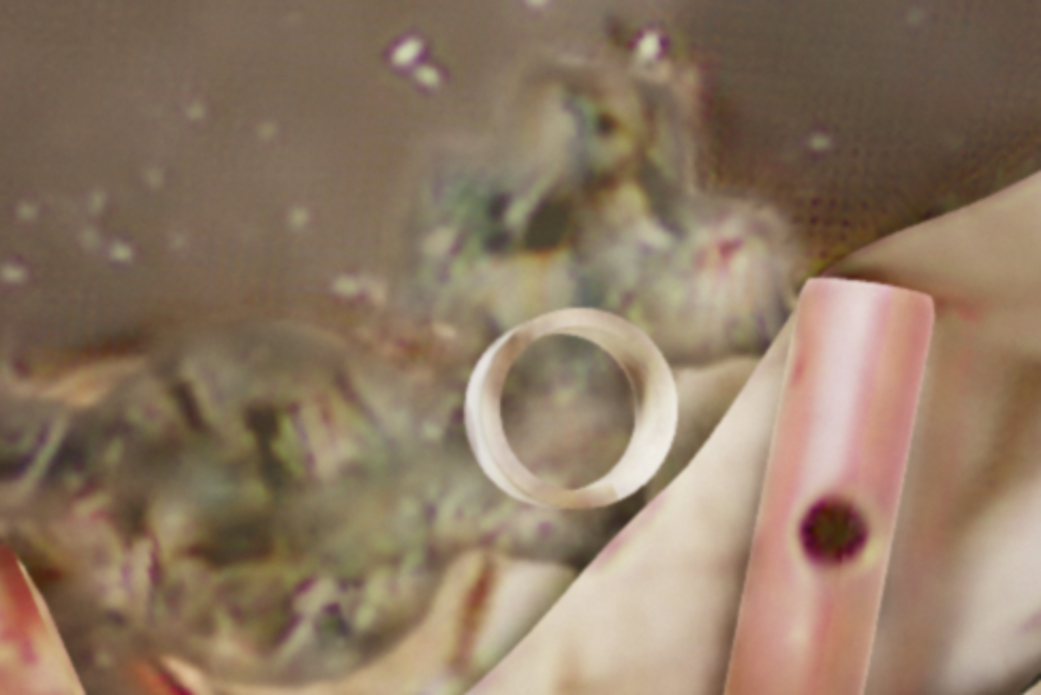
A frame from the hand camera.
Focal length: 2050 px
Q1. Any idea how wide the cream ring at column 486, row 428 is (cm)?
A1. Approximately 3.1 centimetres.

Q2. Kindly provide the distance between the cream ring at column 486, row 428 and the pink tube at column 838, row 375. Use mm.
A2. It comes to 49 millimetres.

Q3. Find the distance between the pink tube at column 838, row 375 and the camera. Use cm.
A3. The pink tube at column 838, row 375 sits about 27.0 centimetres away.

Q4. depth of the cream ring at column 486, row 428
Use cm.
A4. The depth is 29.0 centimetres.

